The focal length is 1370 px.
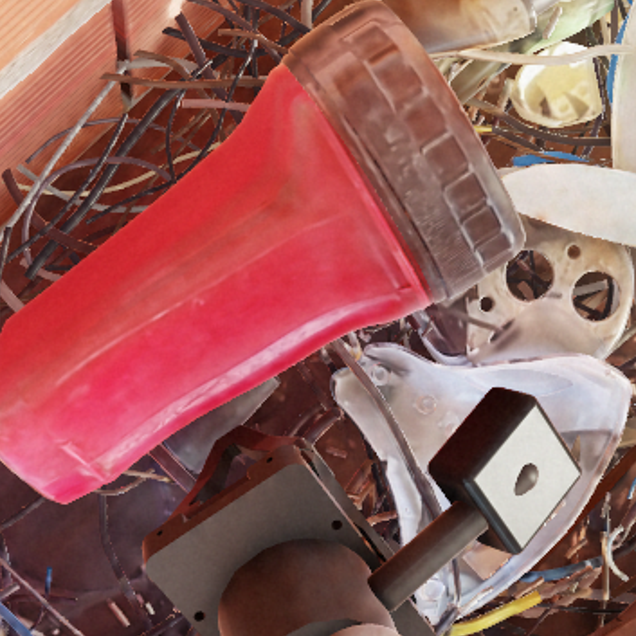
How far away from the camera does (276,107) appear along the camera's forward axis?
1.660 ft

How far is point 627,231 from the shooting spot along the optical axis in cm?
60.0

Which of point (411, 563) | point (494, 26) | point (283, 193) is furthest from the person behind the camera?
point (494, 26)

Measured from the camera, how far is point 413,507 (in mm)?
603

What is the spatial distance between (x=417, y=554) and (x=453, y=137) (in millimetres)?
145

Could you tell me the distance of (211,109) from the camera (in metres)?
0.619

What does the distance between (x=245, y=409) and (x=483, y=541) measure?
0.518 feet

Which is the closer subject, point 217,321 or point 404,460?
point 217,321

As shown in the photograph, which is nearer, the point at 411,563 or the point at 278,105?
the point at 411,563

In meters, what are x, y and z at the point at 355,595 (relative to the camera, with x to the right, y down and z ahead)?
(0.012, 0.090, 0.453)

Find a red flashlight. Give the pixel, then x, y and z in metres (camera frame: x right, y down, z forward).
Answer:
(345, 182), at (0.010, -0.048, 0.490)

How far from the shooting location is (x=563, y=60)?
23.13 inches

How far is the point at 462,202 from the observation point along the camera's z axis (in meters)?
0.494

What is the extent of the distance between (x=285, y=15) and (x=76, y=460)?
22.1 centimetres

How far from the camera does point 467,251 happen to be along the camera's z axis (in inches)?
20.02

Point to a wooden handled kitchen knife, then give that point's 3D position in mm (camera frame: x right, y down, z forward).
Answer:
[588,204], at (118, -49, 597)

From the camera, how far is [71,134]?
60.6 centimetres

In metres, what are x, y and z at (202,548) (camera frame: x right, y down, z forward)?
(-0.039, 0.078, 0.469)

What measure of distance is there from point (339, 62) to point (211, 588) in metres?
0.191
